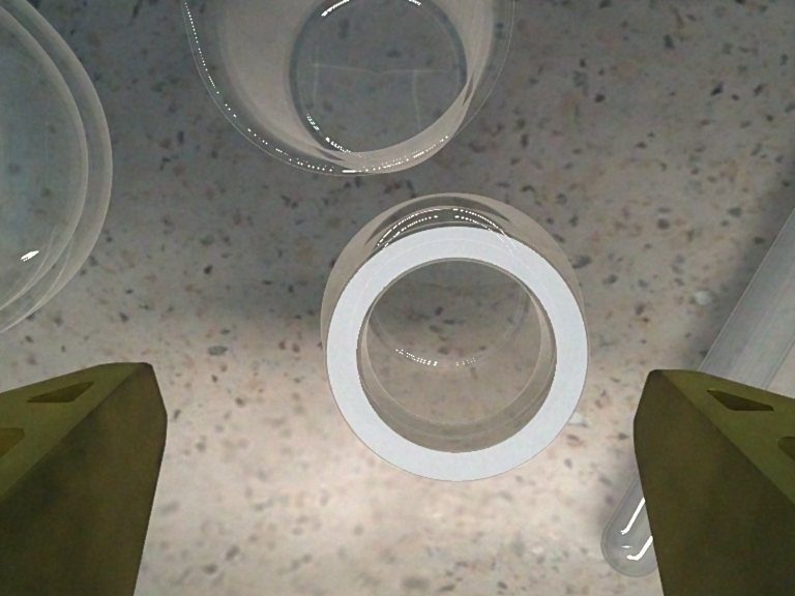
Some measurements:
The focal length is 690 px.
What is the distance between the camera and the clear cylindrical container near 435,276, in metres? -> The clear cylindrical container near 435,276 sits about 0.160 m away.
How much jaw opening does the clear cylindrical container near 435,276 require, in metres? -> Best guess: 0.034 m.
